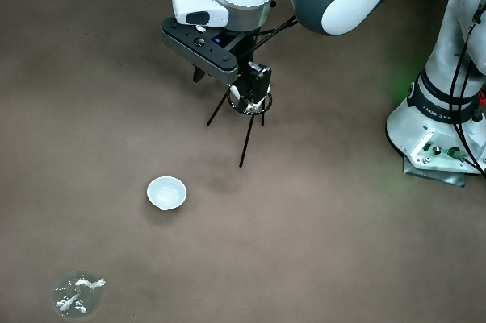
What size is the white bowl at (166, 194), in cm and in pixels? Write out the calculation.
Actual span ≈ 6.3 cm
Opposite edges: (154, 180), (179, 205)
Apparent span = √((179 - 154)² + (205 - 180)²) = 35 px
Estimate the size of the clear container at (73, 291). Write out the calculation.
Actual span ≈ 7.8 cm
Opposite edges: (64, 320), (88, 271)
Apparent span = √((88 - 64)² + (320 - 271)²) = 55 px
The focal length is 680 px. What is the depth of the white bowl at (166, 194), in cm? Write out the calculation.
Depth = focal length · actual span / apparent span = 680 · 6.3 / 35 = 122.4 cm
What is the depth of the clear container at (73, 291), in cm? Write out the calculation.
Depth = focal length · actual span / apparent span = 680 · 7.8 / 55 = 96.4 cm
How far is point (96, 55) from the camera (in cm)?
134.0
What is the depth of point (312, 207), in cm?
125.0
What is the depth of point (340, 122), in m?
1.385
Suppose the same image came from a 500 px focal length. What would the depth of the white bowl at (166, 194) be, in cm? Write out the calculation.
Depth = focal length · actual span / apparent span = 500 · 6.3 / 35 = 90.0 cm
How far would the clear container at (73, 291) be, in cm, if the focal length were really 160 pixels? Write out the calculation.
Depth = focal length · actual span / apparent span = 160 · 7.8 / 55 = 22.7 cm
